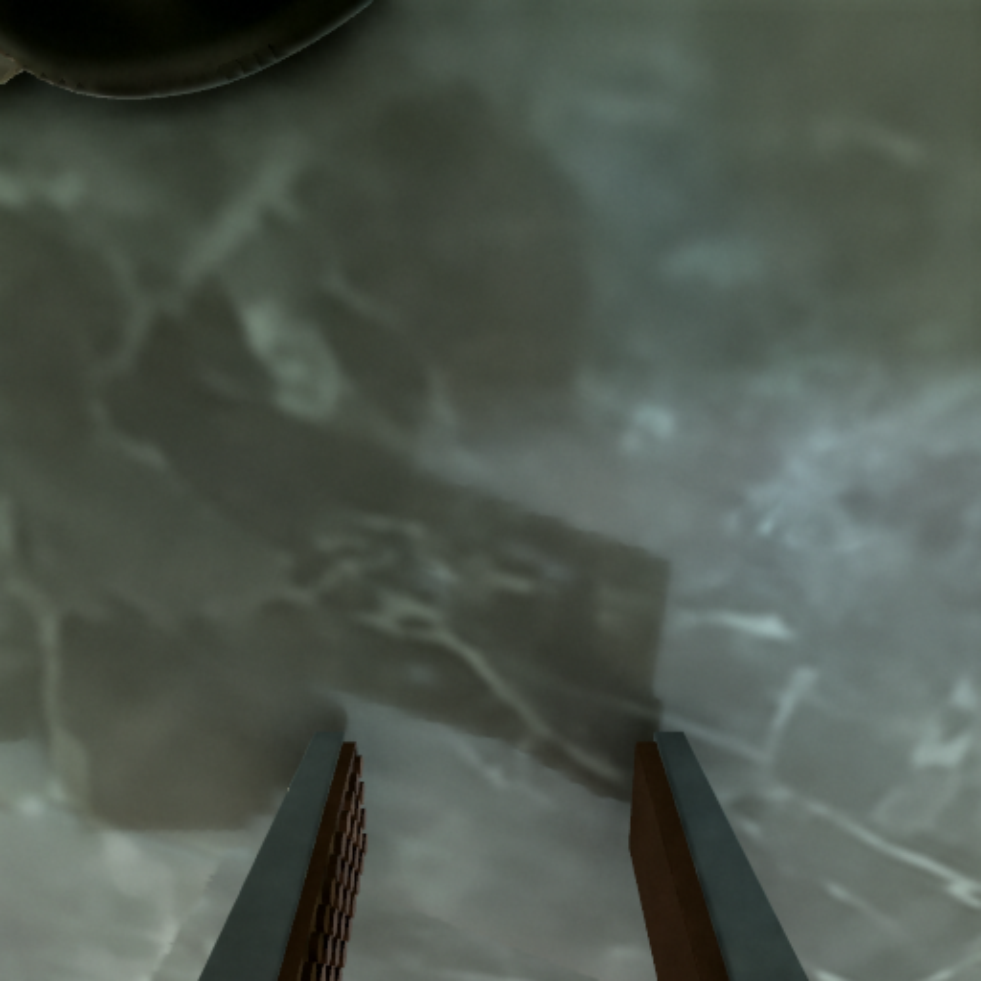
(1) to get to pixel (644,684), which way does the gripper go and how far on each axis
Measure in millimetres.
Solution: right: 23 mm / up: 16 mm / forward: 5 mm
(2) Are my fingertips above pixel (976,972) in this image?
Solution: yes
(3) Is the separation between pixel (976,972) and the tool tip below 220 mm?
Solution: yes
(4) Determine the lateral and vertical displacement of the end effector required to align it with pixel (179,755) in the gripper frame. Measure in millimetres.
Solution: left: 52 mm / up: 2 mm
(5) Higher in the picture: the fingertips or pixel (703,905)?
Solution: the fingertips
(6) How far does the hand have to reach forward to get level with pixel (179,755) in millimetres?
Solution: ~6 mm
